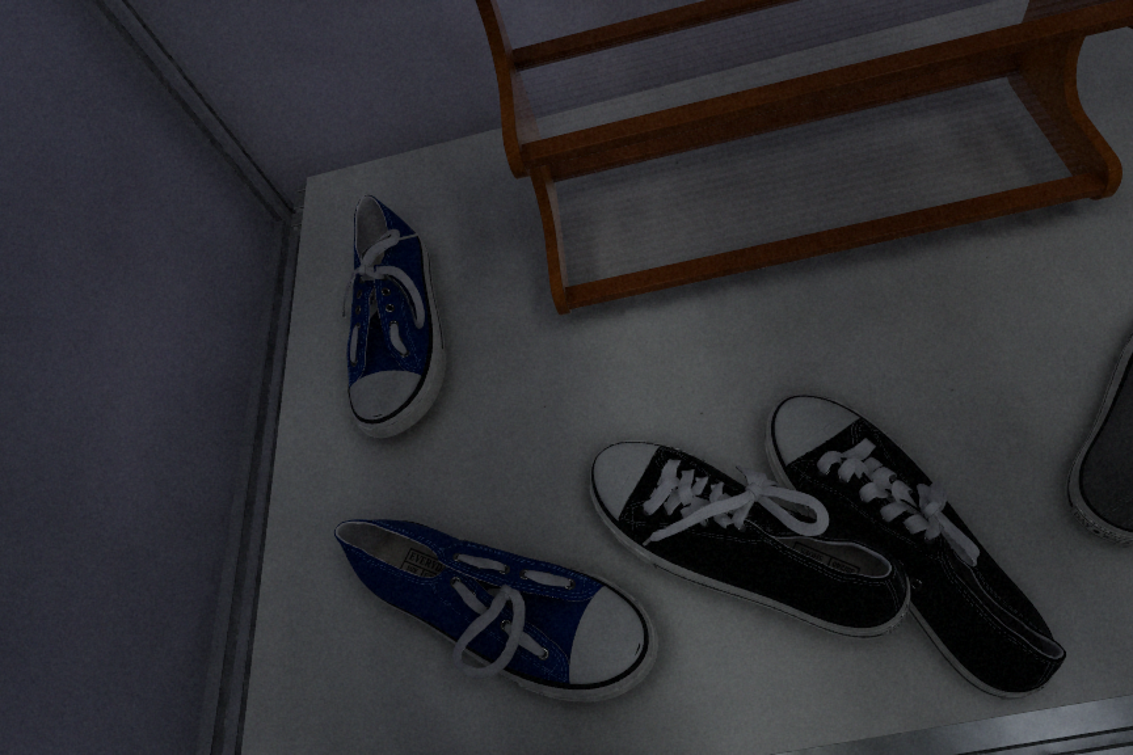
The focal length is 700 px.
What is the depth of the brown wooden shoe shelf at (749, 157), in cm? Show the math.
Actual span ≈ 51.1 cm
Opposite edges: (507, 157), (1118, 157)
Apparent span = 1118 - 507 = 611 px
Distance from the camera = focal length × actual span / apparent span = 700 × 51.1 / 611 = 58.5 cm
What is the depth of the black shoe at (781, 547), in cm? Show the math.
Actual span ≈ 24.4 cm
Opposite edges: (588, 478), (909, 593)
Apparent span = √((909 - 588)² + (593 - 478)²) = 341 px
Distance from the camera = focal length × actual span / apparent span = 700 × 24.4 / 341 = 50.1 cm
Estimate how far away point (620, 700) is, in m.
0.51
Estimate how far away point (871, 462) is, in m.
0.51
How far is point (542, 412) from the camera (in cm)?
63.9
